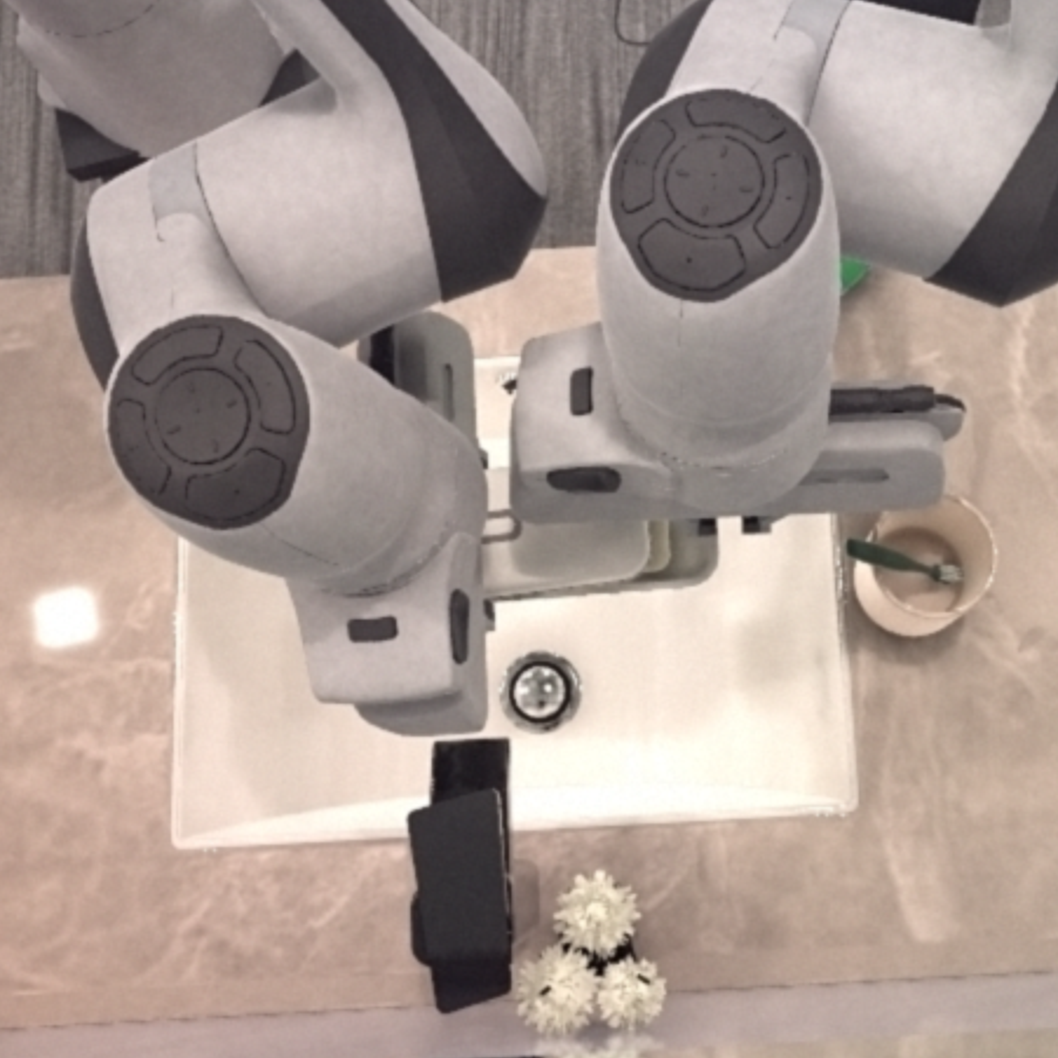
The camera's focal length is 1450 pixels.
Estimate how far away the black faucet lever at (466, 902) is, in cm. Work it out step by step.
Actual size: about 10.4 cm
Edge pixels: (451, 800), (482, 1001)
Size in pixels = sqrt((482 - 451)^2 + (1001 - 800)^2) = 203 px
Depth = focal length * actual size / size in pixels = 1450 * 10.4 / 203 = 74.3 cm
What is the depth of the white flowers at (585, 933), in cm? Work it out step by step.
Actual size: about 7.3 cm
Edge pixels: (581, 875), (592, 1013)
Size in pixels = sqrt((592 - 581)^2 + (1013 - 875)^2) = 138 px
Depth = focal length * actual size / size in pixels = 1450 * 7.3 / 138 = 76.7 cm
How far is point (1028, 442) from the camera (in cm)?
97.7
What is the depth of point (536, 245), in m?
1.855
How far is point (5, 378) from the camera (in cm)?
99.6
